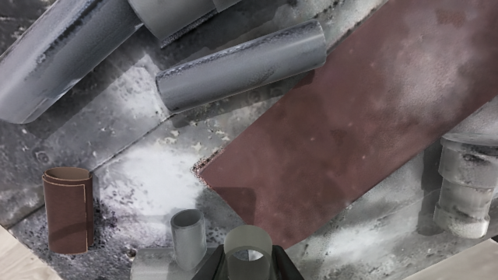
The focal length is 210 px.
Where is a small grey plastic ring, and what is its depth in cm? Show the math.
Location: (261, 244)
Opposite edges: (225, 252), (271, 252)
Span in the image = 271 - 225 = 46 px
Actual span ≈ 1.8 cm
Distance = focal length × actual span / span in the image = 210 × 1.8 / 46 = 8.2 cm
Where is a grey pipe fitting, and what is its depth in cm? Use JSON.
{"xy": [475, 157], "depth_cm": 13.0}
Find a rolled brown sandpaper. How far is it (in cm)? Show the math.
Location: (68, 227)
Opposite edges: (66, 166), (70, 254)
Span in the image = √((70 - 66)² + (254 - 166)²) = 88 px
Actual span ≈ 6.6 cm
Distance = focal length × actual span / span in the image = 210 × 6.6 / 88 = 15.8 cm
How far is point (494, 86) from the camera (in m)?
0.141
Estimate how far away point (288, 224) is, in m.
0.169
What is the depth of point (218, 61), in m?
0.118
